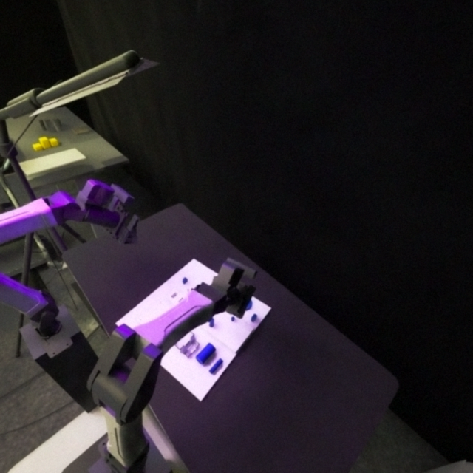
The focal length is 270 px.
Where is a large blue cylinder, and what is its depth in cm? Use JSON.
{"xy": [204, 352], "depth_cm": 83.9}
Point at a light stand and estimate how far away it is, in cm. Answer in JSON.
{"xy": [86, 87], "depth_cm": 55.0}
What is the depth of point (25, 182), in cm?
102.0
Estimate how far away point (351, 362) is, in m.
0.89
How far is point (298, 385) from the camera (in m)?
0.82
